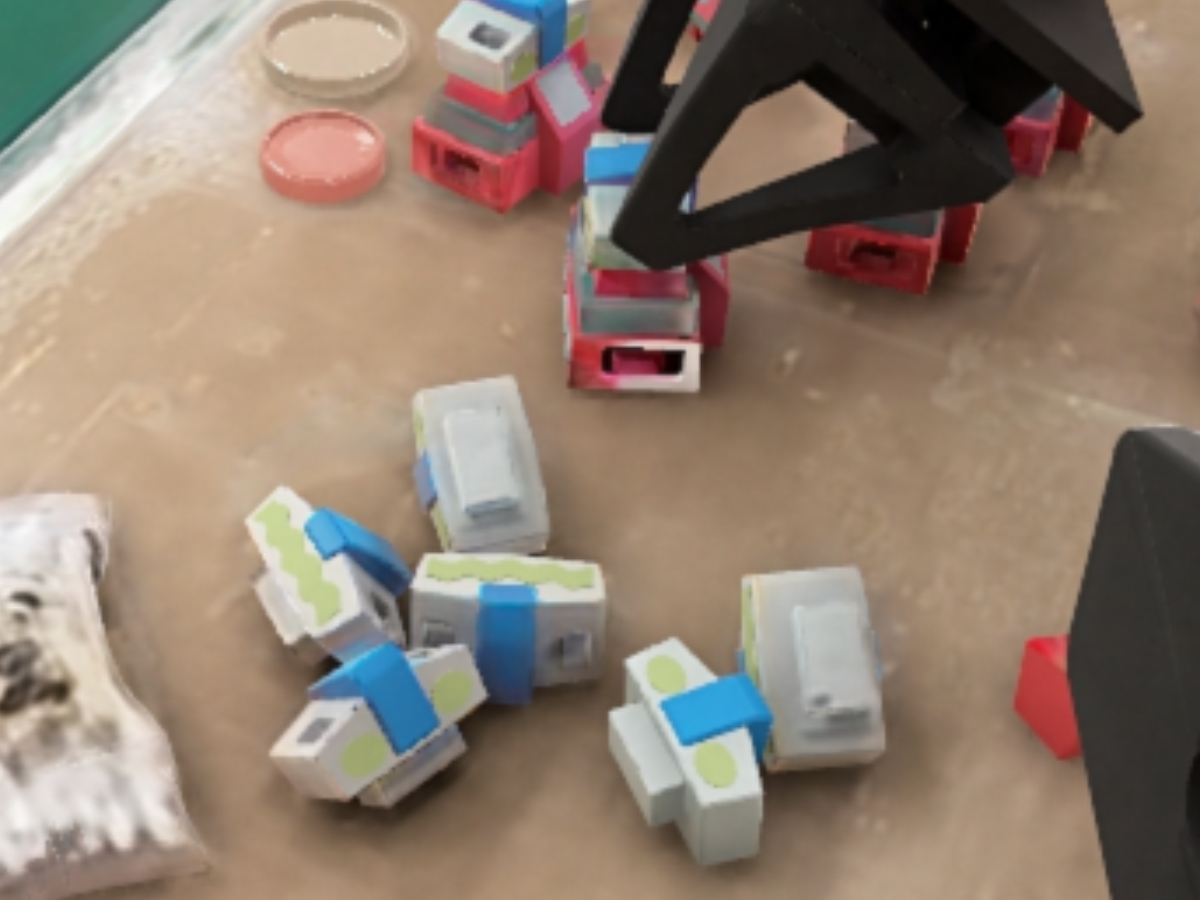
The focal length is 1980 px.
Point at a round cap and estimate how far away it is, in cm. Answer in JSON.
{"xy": [355, 43], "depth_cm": 54.3}
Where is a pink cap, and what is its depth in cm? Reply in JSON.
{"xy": [309, 169], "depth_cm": 49.9}
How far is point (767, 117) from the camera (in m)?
0.522
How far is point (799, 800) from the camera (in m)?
0.369
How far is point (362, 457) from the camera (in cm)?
43.4
